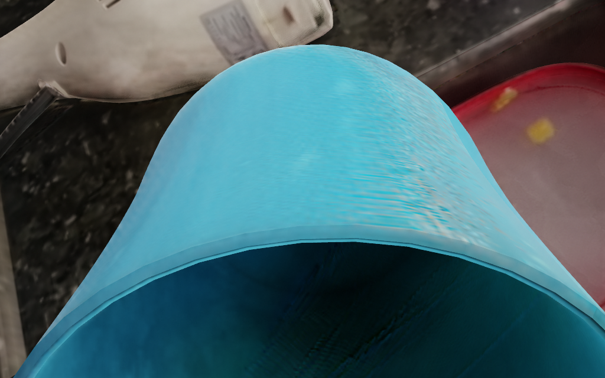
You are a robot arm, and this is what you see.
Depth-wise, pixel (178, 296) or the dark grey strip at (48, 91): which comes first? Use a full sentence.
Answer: Of pixel (178, 296) and the dark grey strip at (48, 91), nearest the camera position is pixel (178, 296).
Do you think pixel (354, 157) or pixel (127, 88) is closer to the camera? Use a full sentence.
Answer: For pixel (354, 157) versus pixel (127, 88), closer to the camera is pixel (354, 157).
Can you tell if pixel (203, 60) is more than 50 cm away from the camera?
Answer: Nope.
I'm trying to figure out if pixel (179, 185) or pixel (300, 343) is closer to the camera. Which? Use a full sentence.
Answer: Out of pixel (179, 185) and pixel (300, 343), closest to the camera is pixel (179, 185).
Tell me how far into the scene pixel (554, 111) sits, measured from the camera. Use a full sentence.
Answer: From where the picture was taken, pixel (554, 111) is about 41.5 cm away.
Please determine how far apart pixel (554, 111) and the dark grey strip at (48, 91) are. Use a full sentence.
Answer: The vector from pixel (554, 111) to the dark grey strip at (48, 91) has a length of 30.4 cm.
